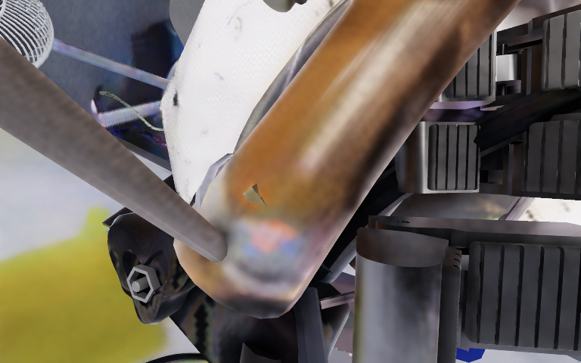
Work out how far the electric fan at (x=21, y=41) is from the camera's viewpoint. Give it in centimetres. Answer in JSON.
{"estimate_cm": 62.4}
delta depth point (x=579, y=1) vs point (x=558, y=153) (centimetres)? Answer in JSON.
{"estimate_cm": 2.2}
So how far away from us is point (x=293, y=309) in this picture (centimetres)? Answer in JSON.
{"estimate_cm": 10.8}
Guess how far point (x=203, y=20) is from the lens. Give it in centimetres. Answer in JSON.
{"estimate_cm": 22.6}
